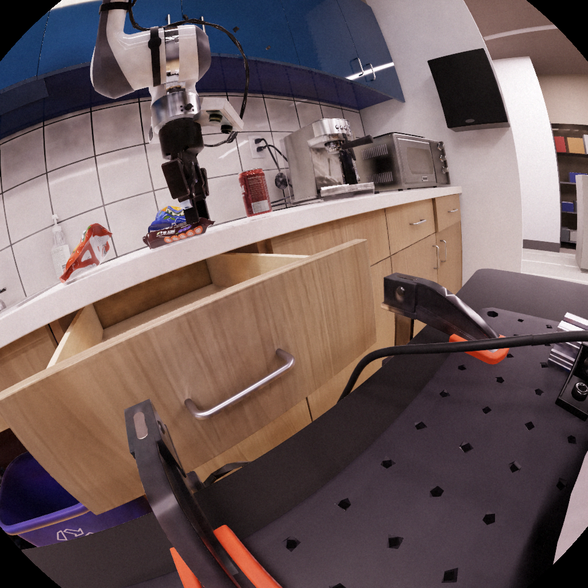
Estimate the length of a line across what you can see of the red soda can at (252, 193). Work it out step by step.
Actual span ≈ 5.7 cm
Edges: (241, 196), (268, 190)
Span in pixels = √((268 - 241)² + (196 - 190)²) = 28 px
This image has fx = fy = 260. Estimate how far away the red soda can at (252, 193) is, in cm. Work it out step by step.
Depth = focal length · actual span / span in pixels = 260 · 5.7 / 28 = 52.9 cm
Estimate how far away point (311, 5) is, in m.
0.66
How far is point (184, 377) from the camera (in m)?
0.19
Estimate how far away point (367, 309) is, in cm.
33.9
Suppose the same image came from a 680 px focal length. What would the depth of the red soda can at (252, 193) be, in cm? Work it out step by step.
Depth = focal length · actual span / span in pixels = 680 · 5.7 / 28 = 138.4 cm
